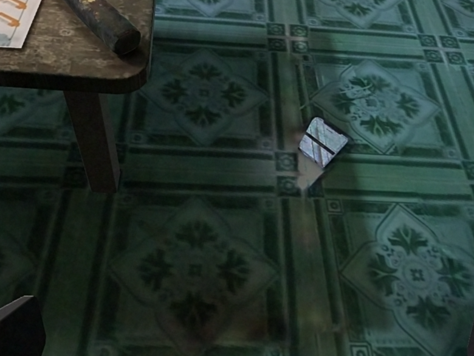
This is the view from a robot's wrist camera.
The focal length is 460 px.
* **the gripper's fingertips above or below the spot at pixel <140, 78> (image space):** below
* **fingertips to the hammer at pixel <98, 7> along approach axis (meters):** 0.361
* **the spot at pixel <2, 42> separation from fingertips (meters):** 0.408
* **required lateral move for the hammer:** left
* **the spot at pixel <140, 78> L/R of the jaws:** left
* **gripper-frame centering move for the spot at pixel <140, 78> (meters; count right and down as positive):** -0.107, 0.032
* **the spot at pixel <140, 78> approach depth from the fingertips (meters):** 0.333
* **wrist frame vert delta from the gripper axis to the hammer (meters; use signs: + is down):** -0.029
